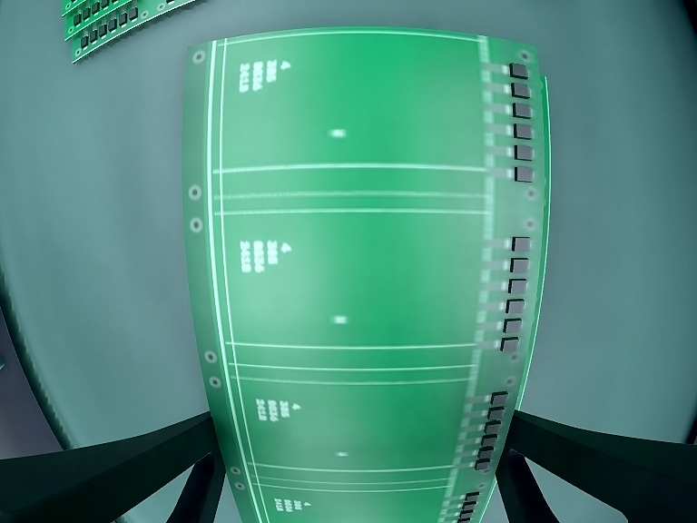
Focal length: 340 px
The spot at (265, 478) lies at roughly 8cm from the camera.
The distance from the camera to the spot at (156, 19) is 8cm.
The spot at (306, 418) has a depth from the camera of 8cm.
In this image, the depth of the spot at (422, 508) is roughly 8cm.
